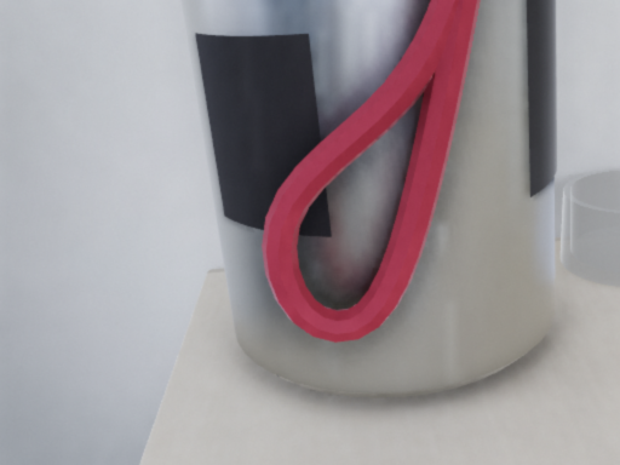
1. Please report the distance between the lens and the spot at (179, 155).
~27.3cm
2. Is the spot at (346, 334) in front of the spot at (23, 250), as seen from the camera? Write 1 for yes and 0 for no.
1
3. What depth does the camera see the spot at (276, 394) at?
~20.7cm
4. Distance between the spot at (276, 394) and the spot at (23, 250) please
~12.5cm
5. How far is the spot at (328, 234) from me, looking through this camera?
~18.2cm
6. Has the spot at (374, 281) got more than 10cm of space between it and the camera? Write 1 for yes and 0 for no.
1
